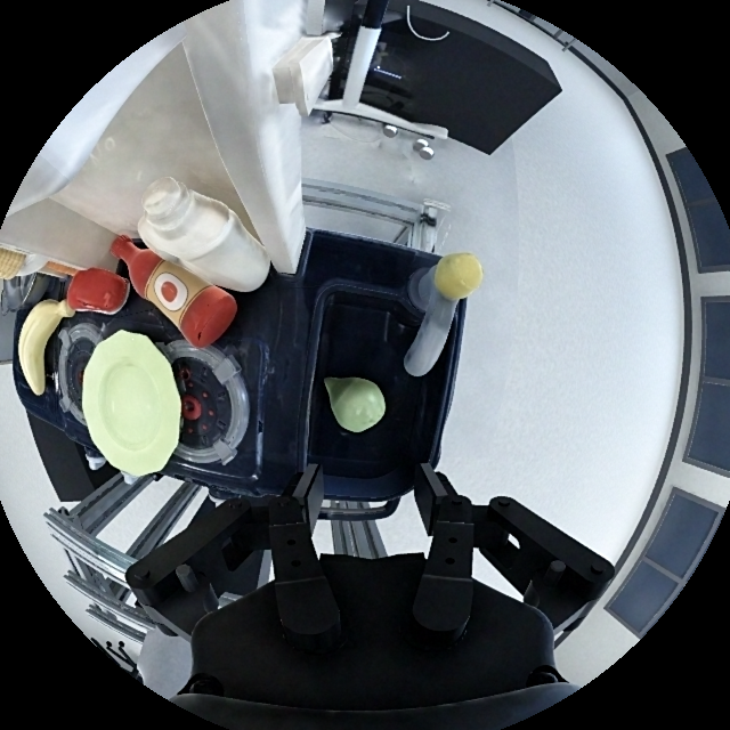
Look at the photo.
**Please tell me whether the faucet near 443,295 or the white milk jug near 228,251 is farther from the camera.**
faucet

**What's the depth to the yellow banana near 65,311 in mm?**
110

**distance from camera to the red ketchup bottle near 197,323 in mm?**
115

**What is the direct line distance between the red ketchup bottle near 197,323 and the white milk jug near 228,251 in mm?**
42

